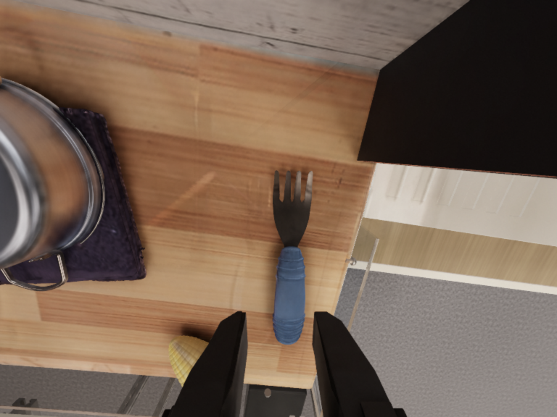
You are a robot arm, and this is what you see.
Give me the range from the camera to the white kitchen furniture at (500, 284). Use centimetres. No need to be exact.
Roughly 29 centimeters.

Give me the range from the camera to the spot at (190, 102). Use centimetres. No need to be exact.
Roughly 11 centimeters.

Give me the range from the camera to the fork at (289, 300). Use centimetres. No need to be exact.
Roughly 13 centimeters.

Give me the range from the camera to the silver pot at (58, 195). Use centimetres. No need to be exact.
Roughly 9 centimeters.

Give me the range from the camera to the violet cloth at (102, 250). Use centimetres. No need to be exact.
Roughly 12 centimeters.

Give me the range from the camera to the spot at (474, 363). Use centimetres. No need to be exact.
Roughly 100 centimeters.

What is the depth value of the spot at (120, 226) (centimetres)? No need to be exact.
The spot at (120, 226) sits about 12 centimeters away.

